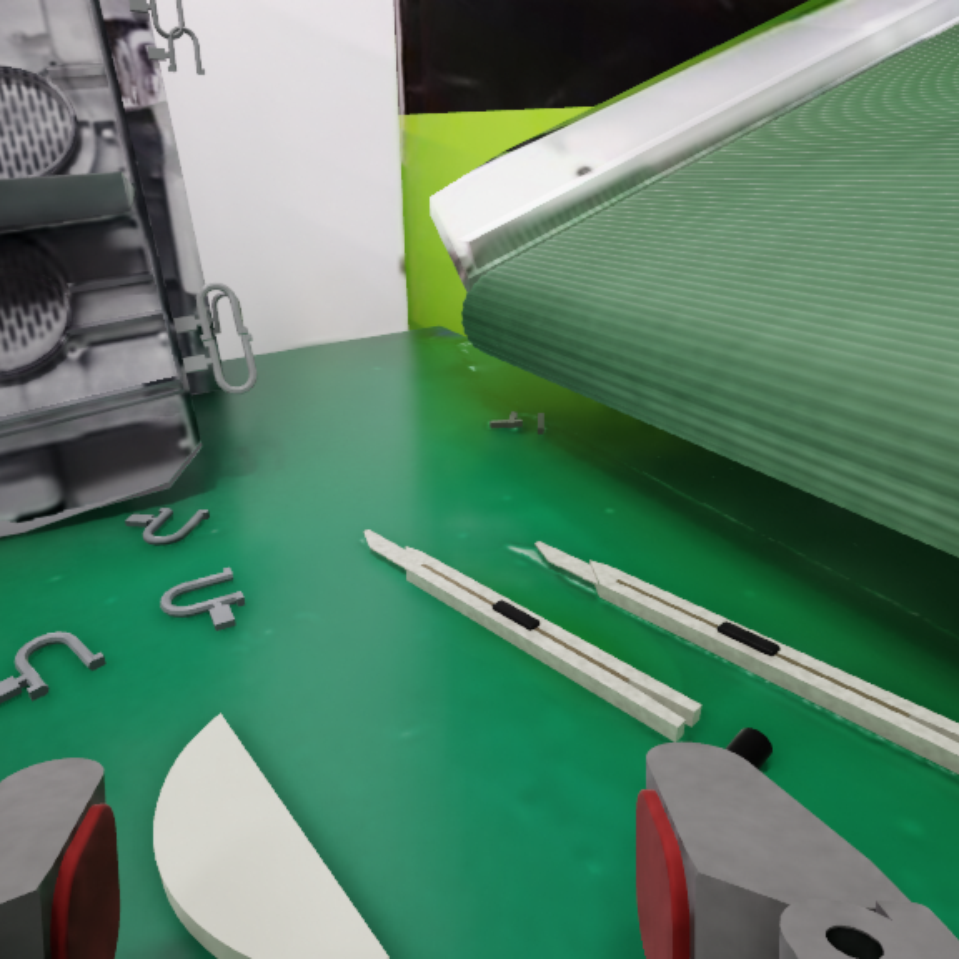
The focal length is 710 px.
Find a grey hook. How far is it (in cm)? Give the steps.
Position in the image: (220, 620)
Edges: (173, 617), (241, 592)
Size in the image = sqrt((241 - 173)**2 + (617 - 592)**2) = 72 px
Real size ~ 2.9 cm
Distance from the camera = focal length * real size / size in the image = 710 * 2.9 / 72 = 28.6 cm
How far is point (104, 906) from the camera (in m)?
0.126
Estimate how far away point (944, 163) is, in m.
0.365
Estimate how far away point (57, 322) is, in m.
0.377
